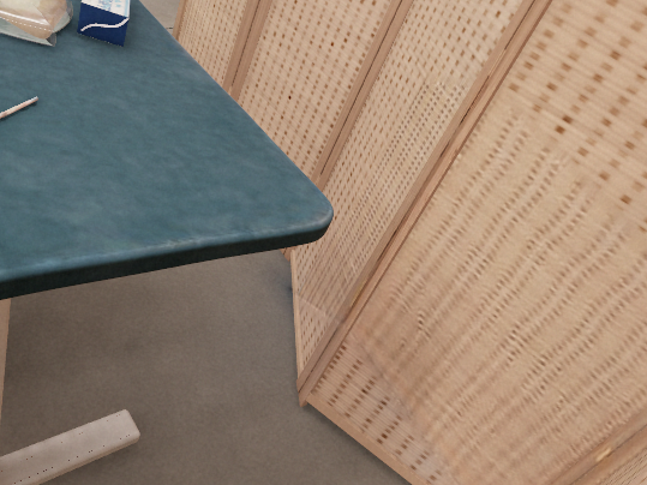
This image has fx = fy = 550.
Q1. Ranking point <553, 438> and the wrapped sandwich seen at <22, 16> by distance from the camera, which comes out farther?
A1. point <553, 438>

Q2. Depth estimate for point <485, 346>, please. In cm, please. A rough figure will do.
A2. 105

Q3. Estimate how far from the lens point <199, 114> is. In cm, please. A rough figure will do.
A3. 72

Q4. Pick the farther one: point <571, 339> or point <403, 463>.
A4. point <403, 463>

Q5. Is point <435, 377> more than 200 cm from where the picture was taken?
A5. no

